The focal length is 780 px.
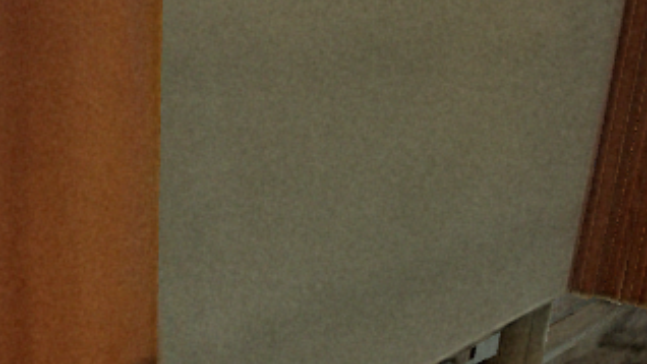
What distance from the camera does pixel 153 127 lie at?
0.187m

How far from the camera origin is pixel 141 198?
18.8 centimetres

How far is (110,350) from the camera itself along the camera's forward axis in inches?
7.40

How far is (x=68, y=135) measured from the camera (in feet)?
0.552
